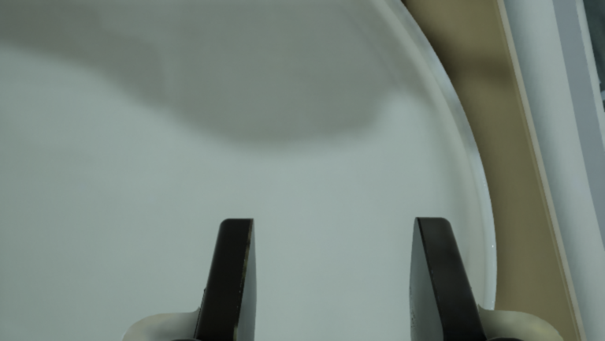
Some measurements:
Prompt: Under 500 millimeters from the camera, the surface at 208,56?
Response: Yes.

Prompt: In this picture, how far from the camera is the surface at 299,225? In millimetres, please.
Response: 217 millimeters.

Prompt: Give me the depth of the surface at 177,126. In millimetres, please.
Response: 218 millimeters.

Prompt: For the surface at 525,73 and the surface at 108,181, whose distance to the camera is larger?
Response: The surface at 108,181.

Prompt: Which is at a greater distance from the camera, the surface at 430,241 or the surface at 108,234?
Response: The surface at 108,234.

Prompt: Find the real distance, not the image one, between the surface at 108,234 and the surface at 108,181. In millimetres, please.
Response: 22 millimeters.

